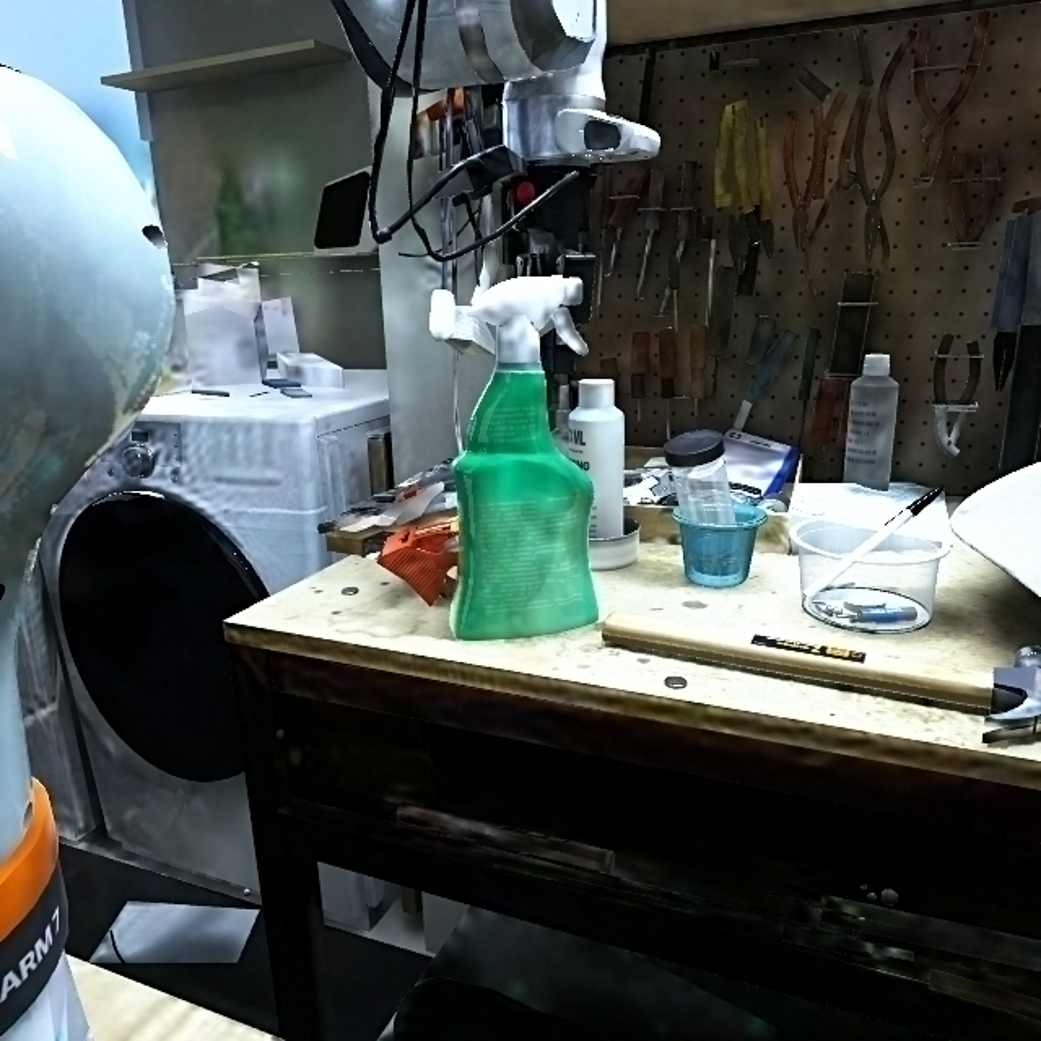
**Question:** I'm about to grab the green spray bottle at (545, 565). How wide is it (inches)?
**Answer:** 4.1

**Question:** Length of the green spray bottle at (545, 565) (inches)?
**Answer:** 8.1

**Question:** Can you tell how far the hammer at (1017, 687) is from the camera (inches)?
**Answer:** 20.2

